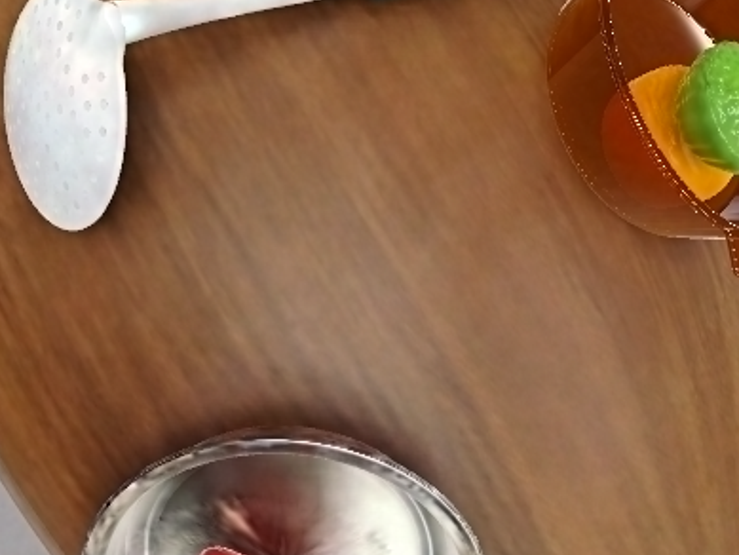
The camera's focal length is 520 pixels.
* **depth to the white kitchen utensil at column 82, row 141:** 3.6 inches.
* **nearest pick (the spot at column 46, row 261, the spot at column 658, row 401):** The spot at column 46, row 261.
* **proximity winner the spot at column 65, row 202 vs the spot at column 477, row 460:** The spot at column 65, row 202.
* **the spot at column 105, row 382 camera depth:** 4.7 inches.
